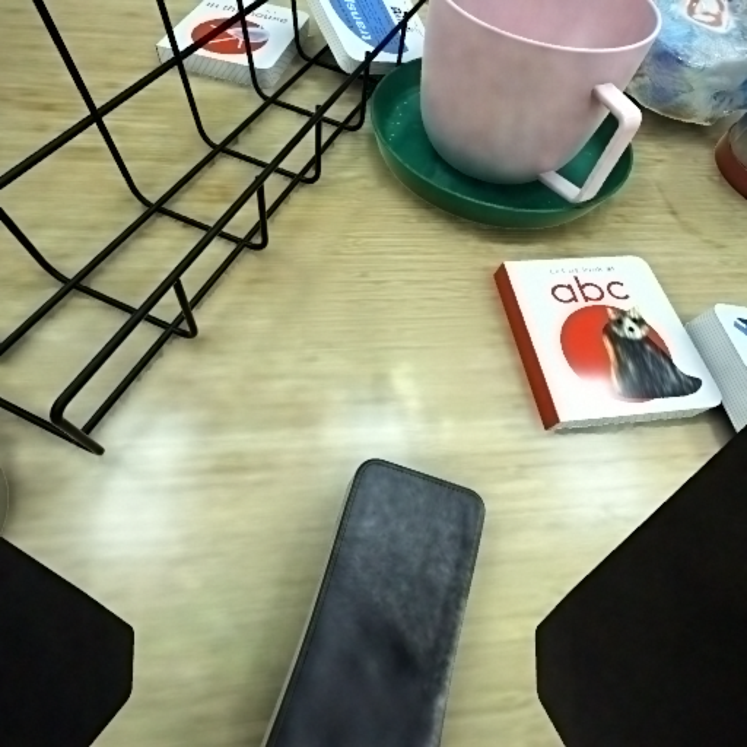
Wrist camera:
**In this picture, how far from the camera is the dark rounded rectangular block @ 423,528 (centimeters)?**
It's 14.7 centimeters away.

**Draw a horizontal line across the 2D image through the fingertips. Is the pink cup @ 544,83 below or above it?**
The pink cup @ 544,83 appears above the fingertips in the 2D image.

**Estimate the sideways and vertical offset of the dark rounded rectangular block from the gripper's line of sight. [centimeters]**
2.5 centimeters to the right and 0.0 centimeters up, then it's aligned.

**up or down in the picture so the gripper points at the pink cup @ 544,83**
Up, as the camera sees it.

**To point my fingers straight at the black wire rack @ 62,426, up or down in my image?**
It's up.

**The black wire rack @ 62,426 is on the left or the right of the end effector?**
left

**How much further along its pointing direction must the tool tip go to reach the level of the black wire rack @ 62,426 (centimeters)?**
Around 6.3 centimeters to go.

